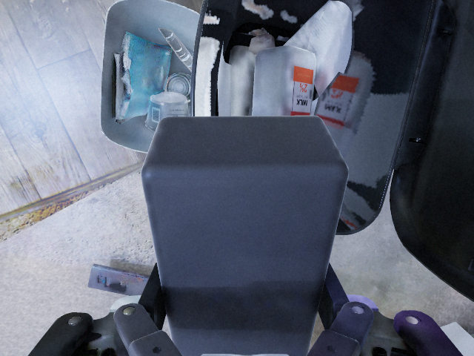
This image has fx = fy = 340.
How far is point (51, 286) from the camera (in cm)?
105.5
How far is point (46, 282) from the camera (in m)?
1.051
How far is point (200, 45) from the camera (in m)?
0.386
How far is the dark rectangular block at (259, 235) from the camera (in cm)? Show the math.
True span ≈ 7.2 cm
Endpoints: (152, 235), (334, 235)
Apparent span = 334 - 152 = 182 px
Distance = focal length * true span / apparent span = 340 * 7.2 / 182 = 13.5 cm
